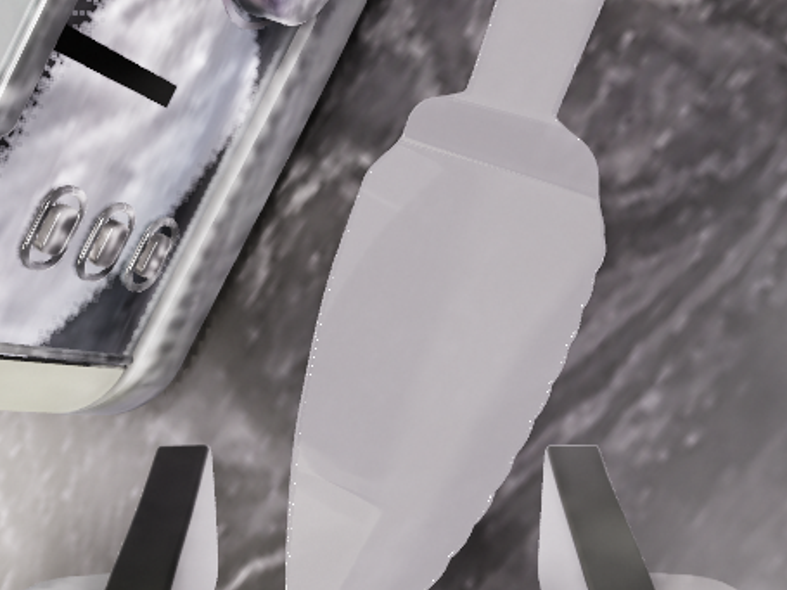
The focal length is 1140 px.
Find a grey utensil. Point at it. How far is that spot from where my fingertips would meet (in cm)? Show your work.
Where the fingertips would meet: pixel (380, 501), depth ≈ 16.0 cm
Grey utensil: pixel (521, 258), depth ≈ 25.4 cm
Ahead = object depth - fingertip depth = 25.4 - 16.0 = 9.4 cm
Right of the fingertips ≈ 3.1 cm
Down from the fingertips ≈ -3.6 cm
Distance = √(ahead² + right² + down²) = √(9.4² + 3.1² + (-3.6)²) = 10.5 cm
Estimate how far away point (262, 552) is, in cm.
26.8
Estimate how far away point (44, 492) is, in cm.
28.6
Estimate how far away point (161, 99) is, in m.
0.214
